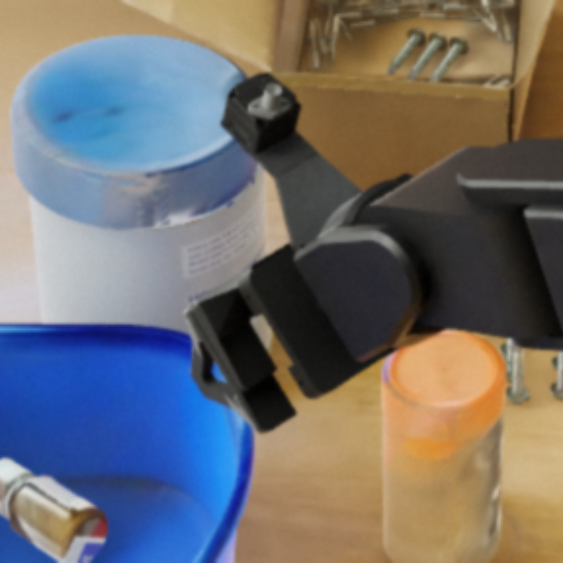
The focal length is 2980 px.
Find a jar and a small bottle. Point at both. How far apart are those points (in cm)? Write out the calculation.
Jar: pixel (438, 515), depth: about 149.6 cm
Small bottle: pixel (32, 515), depth: about 153.3 cm
Gap across the image: about 20.7 cm
Depth gap = 153.3 - 149.6 = 3.7 cm
Total distance = sqrt(gap across the image^2 + depth gap^2) = sqrt(20.7^2 + 3.7^2) = 21.0 cm
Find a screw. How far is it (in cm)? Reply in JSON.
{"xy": [560, 393], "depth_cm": 163.2}
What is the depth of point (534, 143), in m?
1.227
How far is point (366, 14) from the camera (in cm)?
190.6
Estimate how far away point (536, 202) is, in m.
1.188
